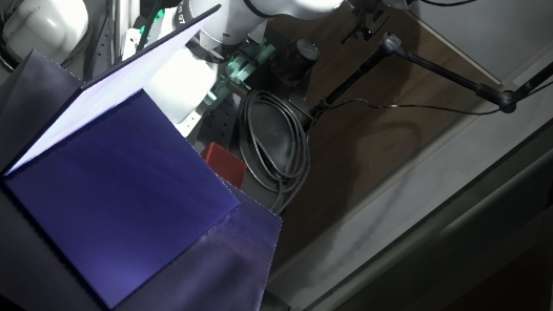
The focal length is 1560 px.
Work out how long the metal cup at pixel <299, 50> is. Use meters. Answer: 0.09 m
I want to know how far the metal cup at pixel <299, 50> is from the camera. Use meters. Answer: 2.81 m
depth from camera for the rounded white shell at pixel <59, 27>
Use meters. Answer: 2.39 m
Which is nearer to the camera, would you say: the open hinged panels at pixel <141, 185> or the cable coil at pixel <280, 103>? Answer: the open hinged panels
Estimate how far the rounded white shell at pixel <59, 27> lies from the cable coil at pixel <280, 103> in the physical scene. Use meters. Answer: 0.55 m
Find the true width of the metal cup at pixel <299, 50>. Use meters. Answer: 0.06 m
